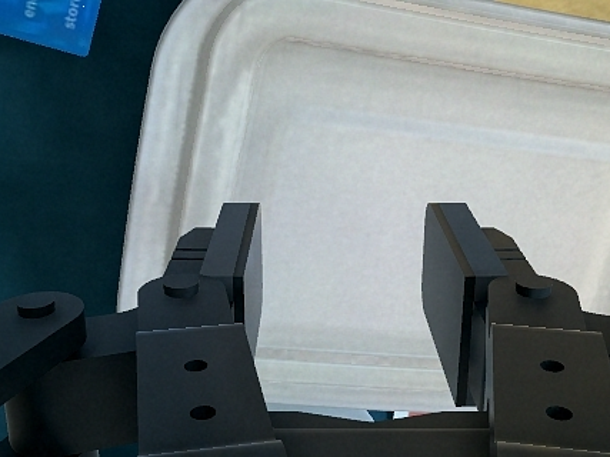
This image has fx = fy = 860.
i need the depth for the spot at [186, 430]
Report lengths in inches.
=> 3.1 inches from the camera.
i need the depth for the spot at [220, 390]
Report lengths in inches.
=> 3.3 inches from the camera.
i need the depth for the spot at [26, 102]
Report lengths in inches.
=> 10.6 inches from the camera.
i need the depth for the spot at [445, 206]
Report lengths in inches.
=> 6.1 inches from the camera.
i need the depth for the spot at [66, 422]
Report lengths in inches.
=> 4.4 inches from the camera.
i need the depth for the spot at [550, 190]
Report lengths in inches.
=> 10.1 inches from the camera.
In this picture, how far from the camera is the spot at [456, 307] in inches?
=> 5.2 inches.
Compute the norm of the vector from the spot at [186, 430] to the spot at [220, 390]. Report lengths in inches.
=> 0.3 inches
